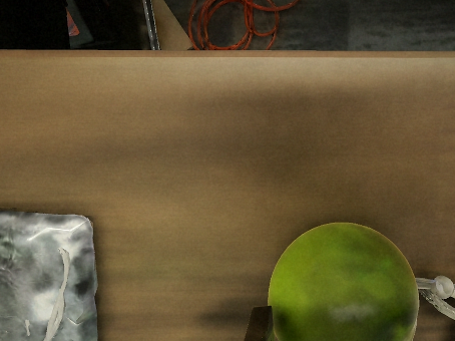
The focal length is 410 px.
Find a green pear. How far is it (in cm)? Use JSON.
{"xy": [349, 312], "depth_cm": 13.9}
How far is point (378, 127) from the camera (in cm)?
18.2
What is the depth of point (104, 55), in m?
0.168
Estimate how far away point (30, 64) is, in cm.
16.8
